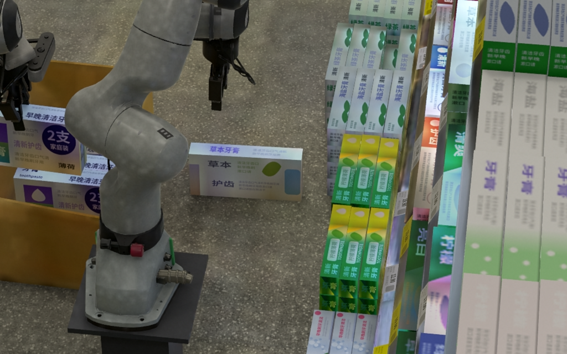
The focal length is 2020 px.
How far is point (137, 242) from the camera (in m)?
3.708
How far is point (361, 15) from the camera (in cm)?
474.7
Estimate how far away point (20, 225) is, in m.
4.131
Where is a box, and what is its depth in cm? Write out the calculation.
Pixel: (273, 165)
Edges: (189, 168), (302, 175)
Size in pixels = √((302 - 189)² + (175 - 168)²) = 113 px
Physical size ≈ 24.9 cm
Distance = focal length × physical size / size in pixels = 2020 × 24.9 / 113 = 445.1 cm
